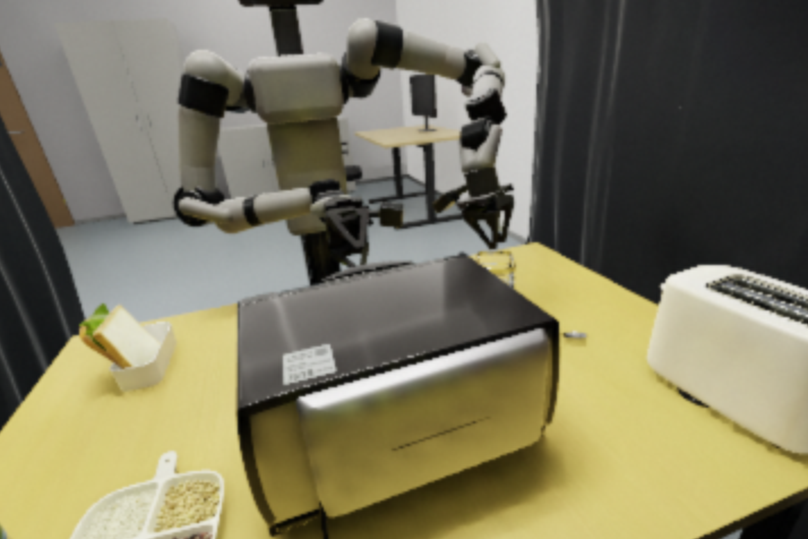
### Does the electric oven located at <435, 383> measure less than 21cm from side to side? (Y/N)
N

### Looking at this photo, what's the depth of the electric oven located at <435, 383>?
41.2cm

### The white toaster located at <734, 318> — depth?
52.1cm

